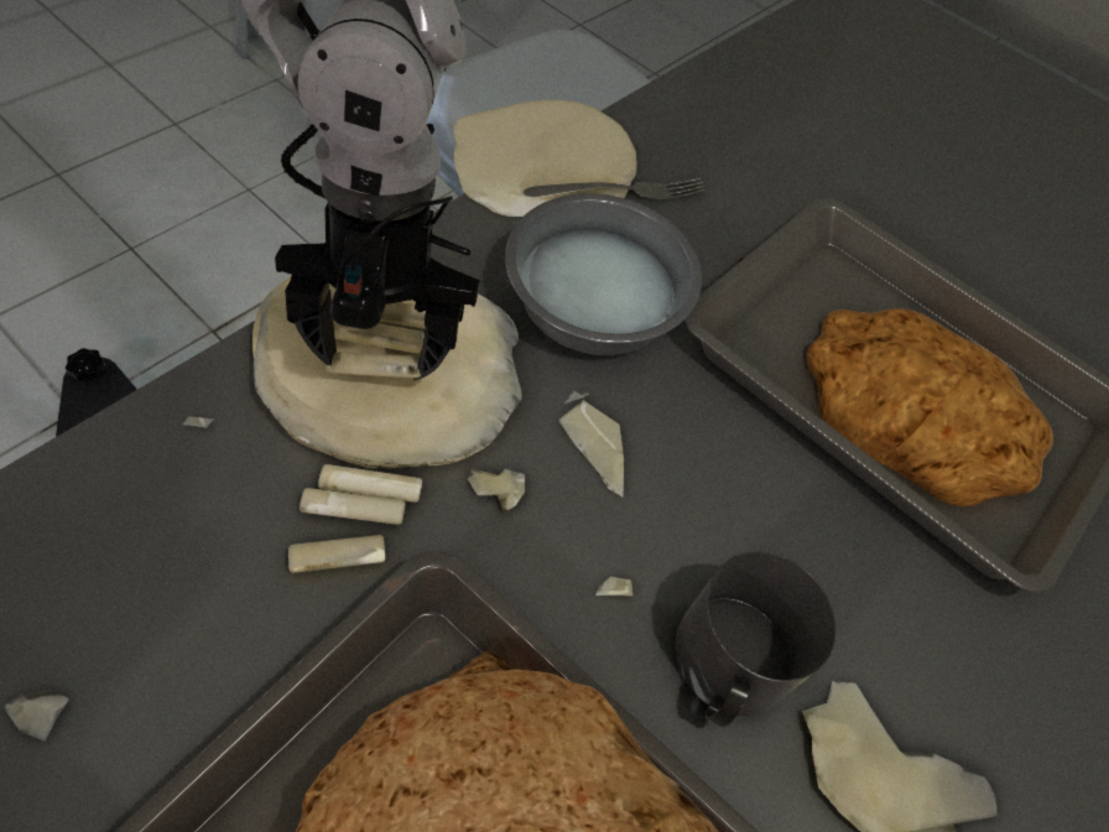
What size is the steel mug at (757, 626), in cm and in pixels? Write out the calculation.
Physical size: about 12.3 cm
Edge pixels: (687, 683), (816, 580)
Apparent size = sqrt((816 - 687)^2 + (683 - 580)^2) = 165 px
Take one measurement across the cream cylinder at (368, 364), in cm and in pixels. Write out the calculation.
Physical size: about 7.1 cm
Edge pixels: (331, 362), (416, 367)
Apparent size = sqrt((416 - 331)^2 + (367 - 362)^2) = 85 px
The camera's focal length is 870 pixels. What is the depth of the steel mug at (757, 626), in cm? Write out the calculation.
Depth = focal length * physical size / apparent size = 870 * 12.3 / 165 = 64.9 cm
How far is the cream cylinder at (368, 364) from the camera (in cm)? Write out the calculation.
Depth = focal length * physical size / apparent size = 870 * 7.1 / 85 = 72.7 cm
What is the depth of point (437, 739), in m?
0.516
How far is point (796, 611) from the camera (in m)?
0.660
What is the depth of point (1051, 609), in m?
0.740
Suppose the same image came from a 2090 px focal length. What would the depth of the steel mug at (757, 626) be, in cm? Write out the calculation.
Depth = focal length * physical size / apparent size = 2090 * 12.3 / 165 = 155.8 cm
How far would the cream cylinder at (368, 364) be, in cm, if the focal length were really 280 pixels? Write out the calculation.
Depth = focal length * physical size / apparent size = 280 * 7.1 / 85 = 23.4 cm
